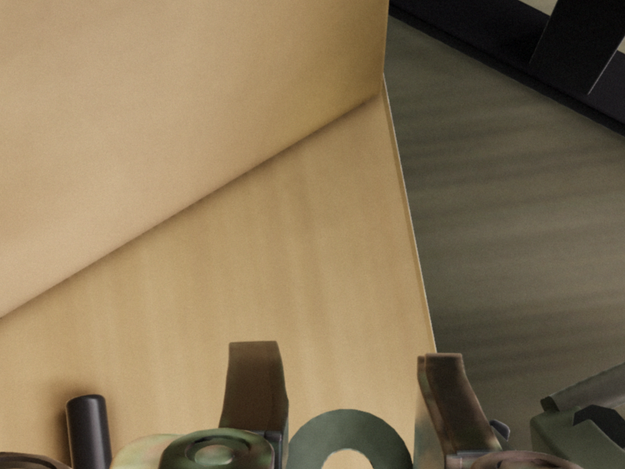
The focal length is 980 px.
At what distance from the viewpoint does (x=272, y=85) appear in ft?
0.831

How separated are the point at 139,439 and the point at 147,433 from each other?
171mm

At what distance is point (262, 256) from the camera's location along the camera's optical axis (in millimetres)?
292

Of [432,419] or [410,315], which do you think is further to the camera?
[410,315]

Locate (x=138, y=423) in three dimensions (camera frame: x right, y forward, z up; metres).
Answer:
(-0.049, 0.280, -0.053)

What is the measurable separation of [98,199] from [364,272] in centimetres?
8.1

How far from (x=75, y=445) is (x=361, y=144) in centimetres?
12.0

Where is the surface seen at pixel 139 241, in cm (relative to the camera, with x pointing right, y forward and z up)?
(-5.1, 29.4, -0.2)

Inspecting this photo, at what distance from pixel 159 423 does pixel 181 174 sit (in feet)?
0.232

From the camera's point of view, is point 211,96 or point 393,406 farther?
point 393,406

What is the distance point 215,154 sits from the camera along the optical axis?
0.272 m

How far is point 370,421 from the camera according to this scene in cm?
14.6

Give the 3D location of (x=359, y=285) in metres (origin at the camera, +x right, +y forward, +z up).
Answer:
(0.014, 0.289, -0.015)

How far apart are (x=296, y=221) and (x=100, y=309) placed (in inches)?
2.47

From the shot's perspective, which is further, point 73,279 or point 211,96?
point 73,279

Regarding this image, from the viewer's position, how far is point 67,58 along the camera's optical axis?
0.619ft

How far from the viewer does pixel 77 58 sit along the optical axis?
191mm

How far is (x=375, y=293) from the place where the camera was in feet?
0.944

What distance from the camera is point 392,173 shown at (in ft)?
0.975

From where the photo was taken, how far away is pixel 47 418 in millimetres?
281

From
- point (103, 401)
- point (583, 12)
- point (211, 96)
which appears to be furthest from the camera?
point (583, 12)

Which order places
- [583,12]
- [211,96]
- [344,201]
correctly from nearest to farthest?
[211,96], [344,201], [583,12]

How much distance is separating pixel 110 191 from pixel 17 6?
0.300 feet
